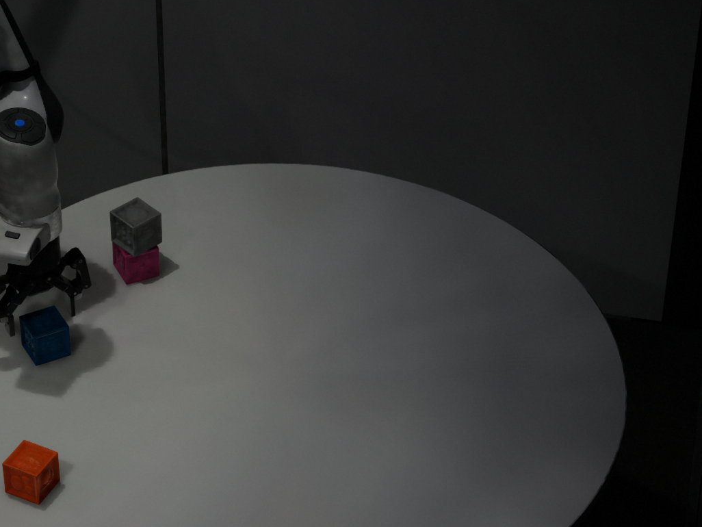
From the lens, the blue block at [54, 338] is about 336cm away.
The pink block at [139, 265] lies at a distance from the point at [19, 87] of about 38cm.
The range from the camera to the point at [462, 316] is 348cm.
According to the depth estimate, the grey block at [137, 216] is 347cm from the camera.
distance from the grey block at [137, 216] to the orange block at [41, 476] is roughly 49cm
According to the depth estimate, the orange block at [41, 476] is 314cm from the camera.
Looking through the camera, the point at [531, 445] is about 327cm away.
